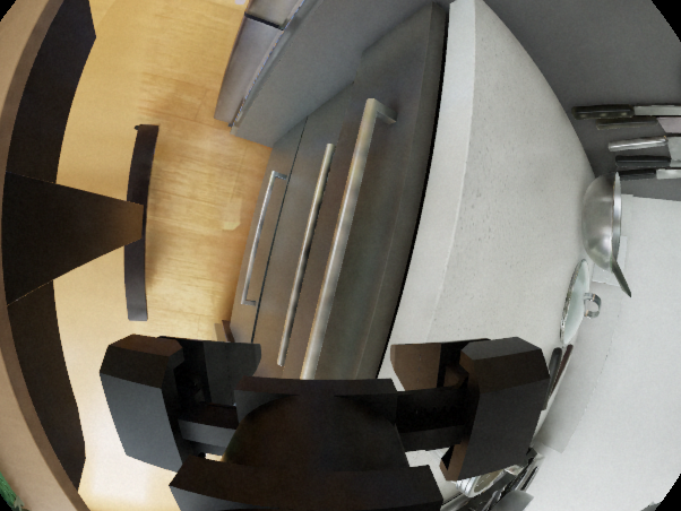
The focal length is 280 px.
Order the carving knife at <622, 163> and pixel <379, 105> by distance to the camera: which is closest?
pixel <379, 105>
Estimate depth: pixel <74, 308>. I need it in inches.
26.9 inches
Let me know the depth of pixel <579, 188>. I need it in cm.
37.0 centimetres
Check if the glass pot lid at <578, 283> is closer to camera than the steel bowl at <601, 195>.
no
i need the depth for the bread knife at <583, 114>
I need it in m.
0.287 metres
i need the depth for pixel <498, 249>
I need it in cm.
22.8 centimetres
